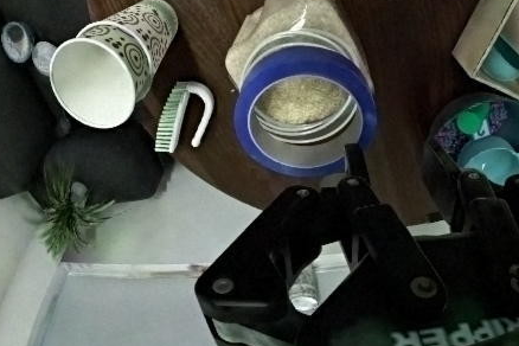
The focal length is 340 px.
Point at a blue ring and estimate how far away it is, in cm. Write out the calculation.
Location: (353, 82)
Opposite edges: (234, 111), (375, 111)
Size in the image = 375 − 234 = 141 px
True size ≈ 9.4 cm
Depth = focal length × true size ÷ size in the image = 340 × 9.4 ÷ 141 = 22.7 cm
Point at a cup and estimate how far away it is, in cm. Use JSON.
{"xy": [155, 29], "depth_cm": 28.1}
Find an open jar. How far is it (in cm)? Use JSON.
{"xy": [319, 26], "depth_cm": 23.1}
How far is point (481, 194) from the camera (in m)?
0.11
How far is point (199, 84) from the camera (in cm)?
38.8
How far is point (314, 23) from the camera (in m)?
0.23
